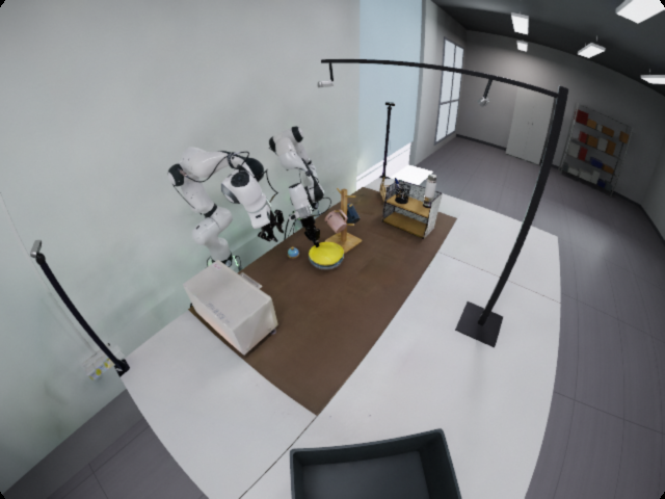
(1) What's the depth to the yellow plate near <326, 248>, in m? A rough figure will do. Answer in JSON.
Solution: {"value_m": 1.5}
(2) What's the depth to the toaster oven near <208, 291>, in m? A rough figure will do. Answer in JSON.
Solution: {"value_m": 1.0}
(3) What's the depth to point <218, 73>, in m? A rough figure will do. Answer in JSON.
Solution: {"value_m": 1.4}
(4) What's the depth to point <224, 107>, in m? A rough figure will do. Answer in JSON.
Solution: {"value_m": 1.5}
